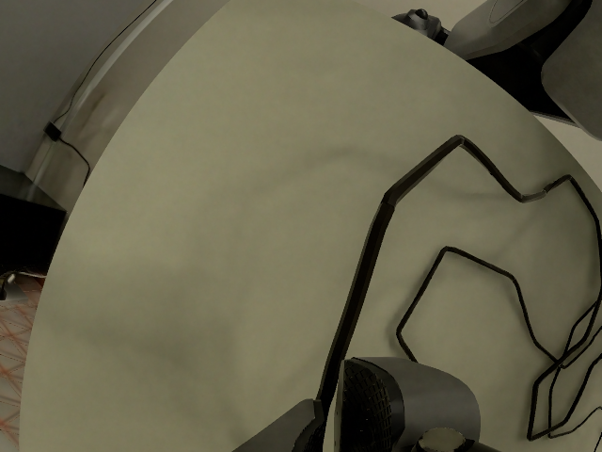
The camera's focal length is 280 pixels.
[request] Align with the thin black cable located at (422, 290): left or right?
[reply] Right
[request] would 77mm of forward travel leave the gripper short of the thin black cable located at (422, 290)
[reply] No
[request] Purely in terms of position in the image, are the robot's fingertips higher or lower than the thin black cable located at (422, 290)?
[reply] Lower
